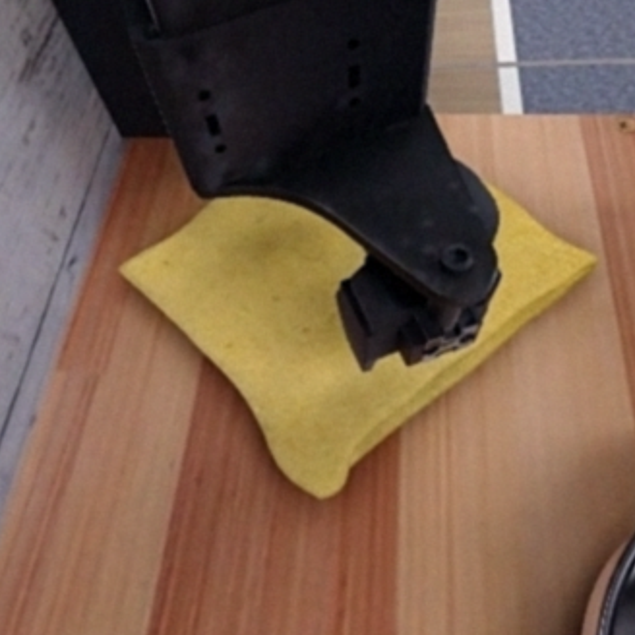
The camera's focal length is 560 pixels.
From the viewpoint of this photo, the surface at (473, 591) is 0.152 metres away.
From the viewpoint of this photo, the surface at (498, 351) is 0.176 metres away.
From the viewpoint of this photo, the surface at (634, 213) is 0.192 metres away.
From the viewpoint of this photo, the surface at (417, 359) is 0.114 metres away.
